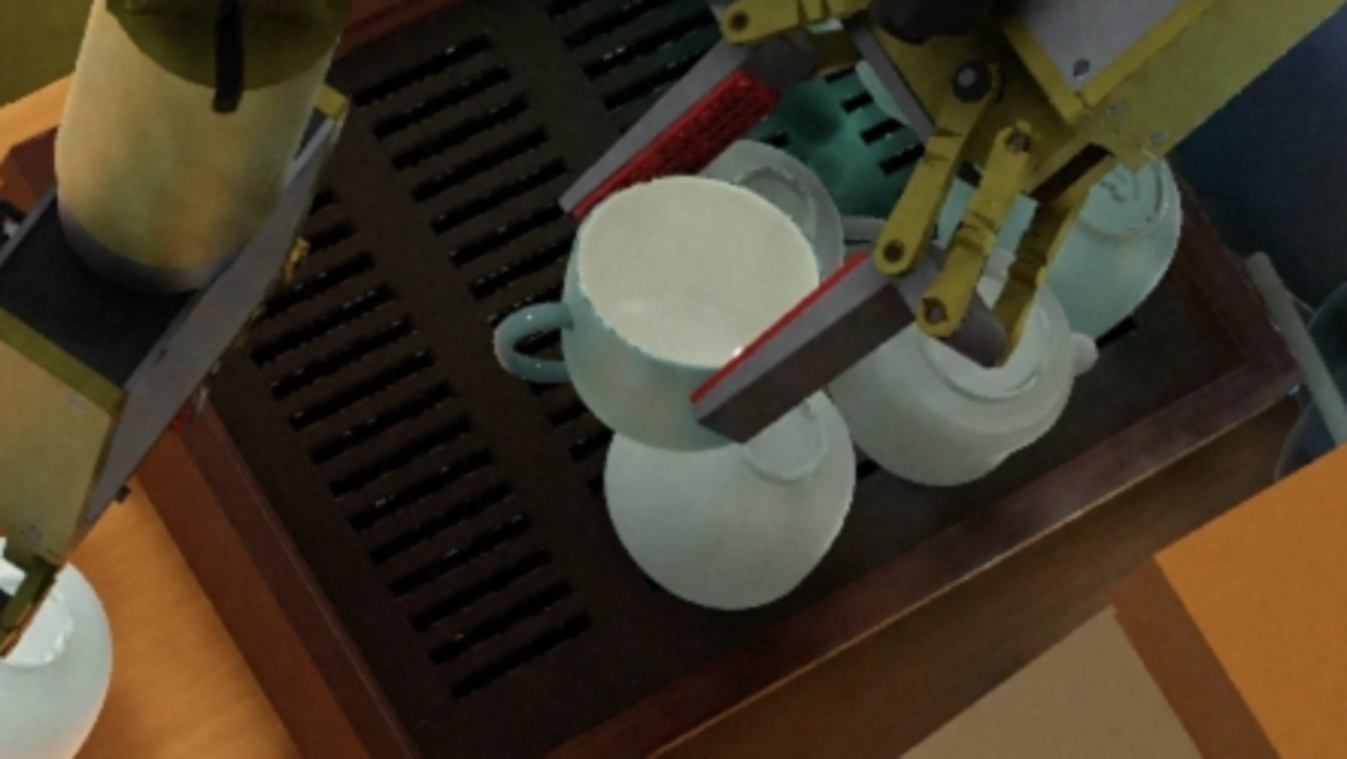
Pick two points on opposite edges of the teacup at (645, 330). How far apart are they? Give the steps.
True size: about 6.8 cm
Edges: (597, 415), (730, 182)
Size in pixels = sqrt((730 - 597)^2 + (415 - 182)^2) = 268 px
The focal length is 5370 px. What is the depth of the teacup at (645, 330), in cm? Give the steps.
Depth = focal length * true size / size in pixels = 5370 * 6.8 / 268 = 136.3 cm
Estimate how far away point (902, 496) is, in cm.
147.9
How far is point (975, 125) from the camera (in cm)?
127.3
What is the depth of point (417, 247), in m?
1.452
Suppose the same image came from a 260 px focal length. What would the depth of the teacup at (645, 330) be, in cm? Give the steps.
Depth = focal length * true size / size in pixels = 260 * 6.8 / 268 = 6.6 cm
